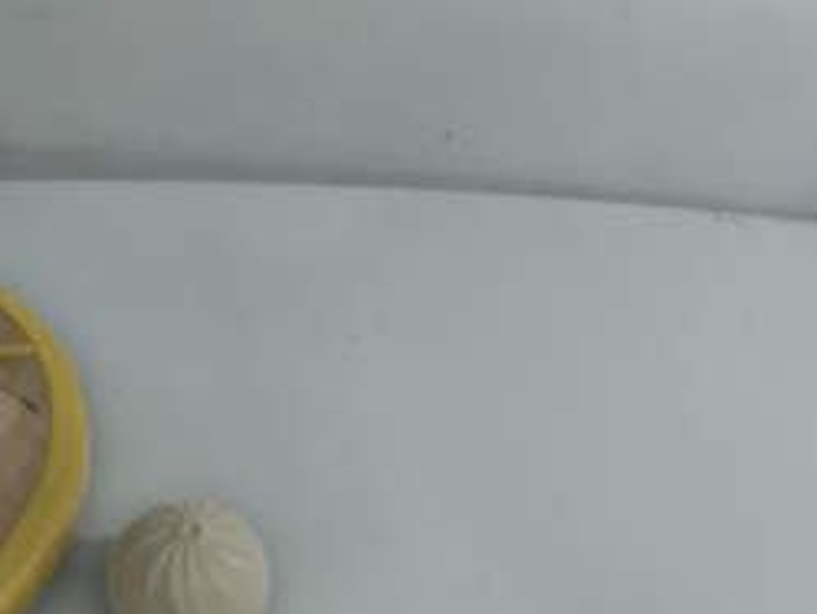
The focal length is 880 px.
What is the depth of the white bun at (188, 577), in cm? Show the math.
Real span ≈ 5.0 cm
Edge pixels: (109, 577), (268, 577)
Span in pixels = 268 − 109 = 159 px
Depth = focal length × real span ÷ span in pixels = 880 × 5.0 ÷ 159 = 27.7 cm
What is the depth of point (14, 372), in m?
0.33
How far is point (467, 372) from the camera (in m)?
0.40
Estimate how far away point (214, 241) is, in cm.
44.3
